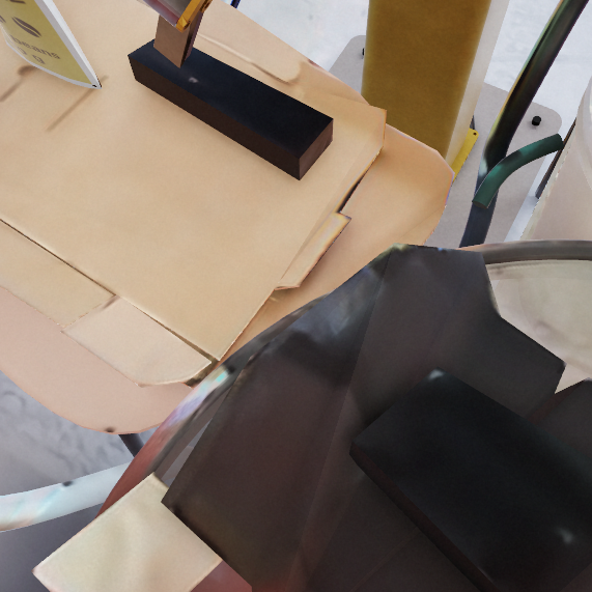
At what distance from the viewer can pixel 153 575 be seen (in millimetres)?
356

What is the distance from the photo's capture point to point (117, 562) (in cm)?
35.8

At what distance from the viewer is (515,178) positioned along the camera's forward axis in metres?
1.261

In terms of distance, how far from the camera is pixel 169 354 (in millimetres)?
558

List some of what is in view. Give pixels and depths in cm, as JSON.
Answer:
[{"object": "small flat cream square", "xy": [128, 580], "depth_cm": 35.5}, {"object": "black rectangular slab", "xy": [460, 491], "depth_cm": 32.7}, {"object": "armchair", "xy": [495, 165], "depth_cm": 70.7}, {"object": "open pouch", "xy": [15, 4], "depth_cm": 58.0}]

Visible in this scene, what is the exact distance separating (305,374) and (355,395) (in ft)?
0.094

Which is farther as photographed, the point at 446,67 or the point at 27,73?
the point at 446,67

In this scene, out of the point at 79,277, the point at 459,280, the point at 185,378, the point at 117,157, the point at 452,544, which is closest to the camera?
the point at 452,544

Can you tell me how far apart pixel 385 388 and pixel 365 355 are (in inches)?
0.89

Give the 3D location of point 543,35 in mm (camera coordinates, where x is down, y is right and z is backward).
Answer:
(-247, 235, -664)

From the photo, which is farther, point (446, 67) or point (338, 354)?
point (446, 67)

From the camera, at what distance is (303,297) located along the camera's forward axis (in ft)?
1.974

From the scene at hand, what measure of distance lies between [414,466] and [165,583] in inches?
5.46

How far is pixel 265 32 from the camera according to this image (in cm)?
68.7

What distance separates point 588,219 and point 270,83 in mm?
311

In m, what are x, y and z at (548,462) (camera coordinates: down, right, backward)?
(0.078, 0.119, -0.330)

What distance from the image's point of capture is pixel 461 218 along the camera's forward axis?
48.39 inches

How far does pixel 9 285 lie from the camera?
575 millimetres
